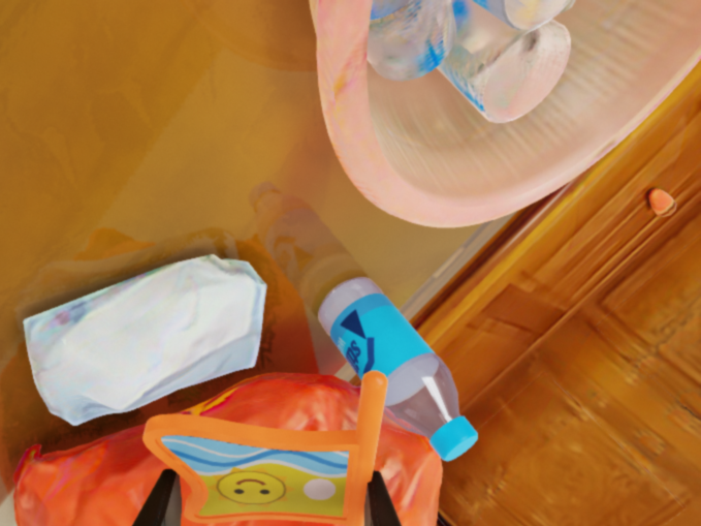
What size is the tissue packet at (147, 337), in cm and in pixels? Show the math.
Actual size ~ 14.5 cm
Opposite edges: (34, 378), (265, 296)
Size in the image = sqrt((265 - 34)**2 + (378 - 296)**2) = 245 px
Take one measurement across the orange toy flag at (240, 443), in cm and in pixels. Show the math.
Actual size ~ 4.6 cm
Opposite edges: (142, 438), (375, 452)
Size in the image = sqrt((375 - 142)**2 + (452 - 438)**2) = 233 px
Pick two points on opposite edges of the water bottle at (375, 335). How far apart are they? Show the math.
Actual size ~ 13.5 cm
Opposite edges: (337, 285), (442, 425)
Size in the image = sqrt((442 - 337)**2 + (425 - 285)**2) = 175 px
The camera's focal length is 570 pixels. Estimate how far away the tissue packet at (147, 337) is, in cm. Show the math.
Distance from the camera = focal length * actual size / size in the image = 570 * 14.5 / 245 = 33.7 cm
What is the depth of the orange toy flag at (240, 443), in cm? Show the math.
Distance from the camera = focal length * actual size / size in the image = 570 * 4.6 / 233 = 11.3 cm
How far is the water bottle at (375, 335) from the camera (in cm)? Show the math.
Distance from the camera = focal length * actual size / size in the image = 570 * 13.5 / 175 = 44.0 cm
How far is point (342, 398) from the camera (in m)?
0.408
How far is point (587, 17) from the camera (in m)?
0.328
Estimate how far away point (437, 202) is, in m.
0.279
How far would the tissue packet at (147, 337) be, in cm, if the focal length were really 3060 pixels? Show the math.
Distance from the camera = focal length * actual size / size in the image = 3060 * 14.5 / 245 = 181.1 cm
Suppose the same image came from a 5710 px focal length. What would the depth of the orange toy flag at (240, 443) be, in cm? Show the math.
Distance from the camera = focal length * actual size / size in the image = 5710 * 4.6 / 233 = 112.7 cm
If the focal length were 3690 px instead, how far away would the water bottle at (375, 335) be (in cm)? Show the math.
Distance from the camera = focal length * actual size / size in the image = 3690 * 13.5 / 175 = 284.7 cm
